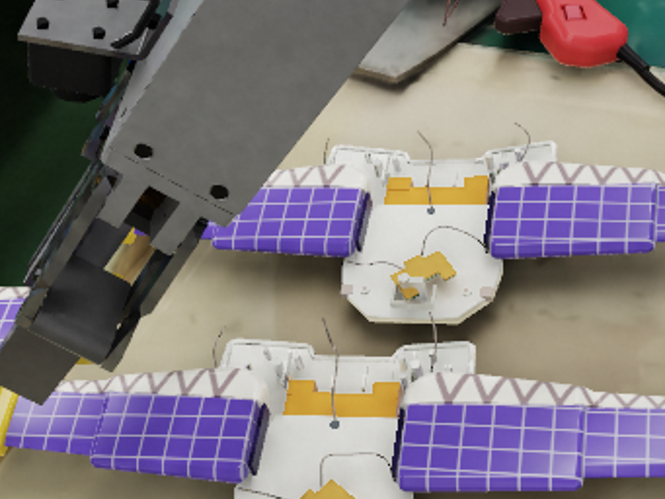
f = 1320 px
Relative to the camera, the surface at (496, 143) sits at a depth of 653 mm.
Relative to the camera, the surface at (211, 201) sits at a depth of 355 mm.
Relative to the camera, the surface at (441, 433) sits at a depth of 497 mm.
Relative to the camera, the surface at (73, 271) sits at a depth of 397 mm.
